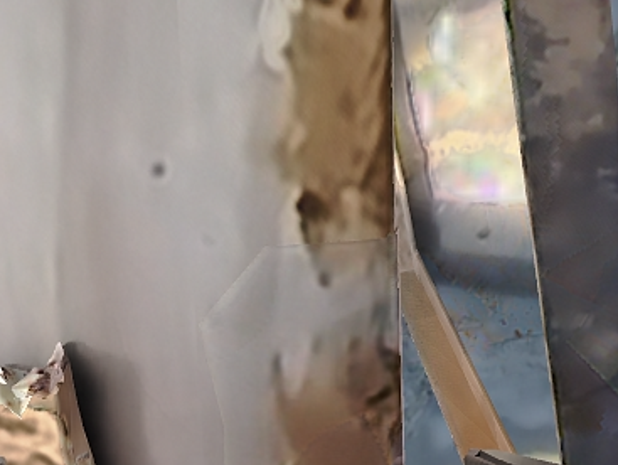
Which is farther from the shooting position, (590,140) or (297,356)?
(590,140)

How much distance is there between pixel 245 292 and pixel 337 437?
3.3 centimetres

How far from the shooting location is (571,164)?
1.093 feet

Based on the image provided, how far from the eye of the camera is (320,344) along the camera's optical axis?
19.0 cm

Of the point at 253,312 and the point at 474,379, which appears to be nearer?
the point at 253,312

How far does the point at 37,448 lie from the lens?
0.18m

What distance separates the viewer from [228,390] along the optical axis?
19.2cm

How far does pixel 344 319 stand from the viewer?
7.45 inches

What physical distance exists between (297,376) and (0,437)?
0.05 metres

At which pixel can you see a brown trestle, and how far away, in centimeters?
(585, 255), 34.5 centimeters

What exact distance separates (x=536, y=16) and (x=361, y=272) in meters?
0.15

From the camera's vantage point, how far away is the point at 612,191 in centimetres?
33.8

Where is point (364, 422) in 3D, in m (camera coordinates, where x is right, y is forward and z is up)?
(0.010, 0.197, -0.033)

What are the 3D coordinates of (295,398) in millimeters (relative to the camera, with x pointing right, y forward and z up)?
(-2, 194, -29)

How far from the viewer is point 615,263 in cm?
34.7

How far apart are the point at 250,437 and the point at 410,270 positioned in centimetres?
74.4

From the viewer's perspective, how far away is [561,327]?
35.3 centimetres
